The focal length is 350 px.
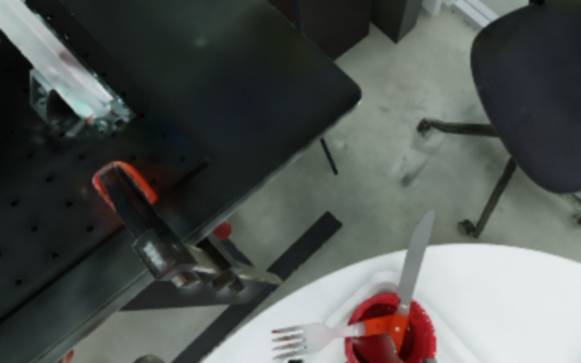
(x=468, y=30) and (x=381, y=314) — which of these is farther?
(x=468, y=30)

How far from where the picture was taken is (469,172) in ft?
3.780

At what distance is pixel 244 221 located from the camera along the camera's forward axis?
1.241 meters

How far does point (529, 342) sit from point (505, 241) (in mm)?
833

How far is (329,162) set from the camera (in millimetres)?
1206

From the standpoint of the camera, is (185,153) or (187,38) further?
(187,38)

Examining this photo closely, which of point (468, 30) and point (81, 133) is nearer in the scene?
point (81, 133)

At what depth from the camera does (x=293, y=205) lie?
123.0 cm

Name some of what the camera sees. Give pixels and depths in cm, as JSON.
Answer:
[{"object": "knife", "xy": [404, 295], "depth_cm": 32.3}, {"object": "fork", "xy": [315, 341], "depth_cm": 30.5}]

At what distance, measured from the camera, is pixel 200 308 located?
1.174 metres

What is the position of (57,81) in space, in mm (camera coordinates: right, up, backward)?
(-156, 72, -310)

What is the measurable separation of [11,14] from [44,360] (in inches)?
10.61

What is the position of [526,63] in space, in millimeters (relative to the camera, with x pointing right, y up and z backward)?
(606, 300, -757)

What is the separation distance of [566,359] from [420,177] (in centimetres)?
88.1

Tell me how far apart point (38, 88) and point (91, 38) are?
0.061 m

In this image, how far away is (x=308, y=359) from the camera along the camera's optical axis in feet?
1.308

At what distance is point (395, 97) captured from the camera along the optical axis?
1.301 m

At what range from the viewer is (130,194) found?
10.72 inches
